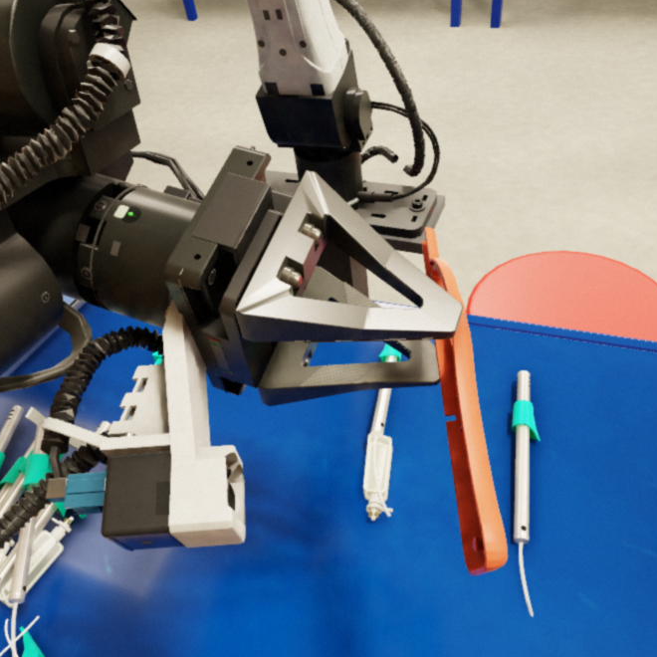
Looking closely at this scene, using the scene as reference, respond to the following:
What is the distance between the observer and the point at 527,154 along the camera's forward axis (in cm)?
205.8

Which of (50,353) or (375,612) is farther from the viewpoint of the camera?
(50,353)

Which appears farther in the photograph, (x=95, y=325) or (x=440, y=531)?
(x=95, y=325)

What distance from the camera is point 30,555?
0.374 meters

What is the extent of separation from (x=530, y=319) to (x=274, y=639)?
0.676 metres

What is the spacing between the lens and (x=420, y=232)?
583 millimetres

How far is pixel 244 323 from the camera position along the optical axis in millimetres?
217

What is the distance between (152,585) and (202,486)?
0.683 feet

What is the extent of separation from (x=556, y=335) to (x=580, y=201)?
1.521 meters

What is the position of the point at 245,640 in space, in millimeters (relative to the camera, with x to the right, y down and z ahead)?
(-48, 178, 348)

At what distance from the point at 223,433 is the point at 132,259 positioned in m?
0.233

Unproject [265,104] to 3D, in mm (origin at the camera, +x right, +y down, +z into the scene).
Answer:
(-52, -184, 514)

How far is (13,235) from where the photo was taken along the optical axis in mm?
233

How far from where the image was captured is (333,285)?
0.292 meters

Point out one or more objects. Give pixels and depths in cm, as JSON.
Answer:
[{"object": "white container", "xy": [44, 554], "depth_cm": 38.6}, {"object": "barrel", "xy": [523, 422], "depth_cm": 41.6}]

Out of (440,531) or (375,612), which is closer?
(375,612)

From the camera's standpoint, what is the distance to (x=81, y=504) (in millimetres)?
218

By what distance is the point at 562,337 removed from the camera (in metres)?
0.484
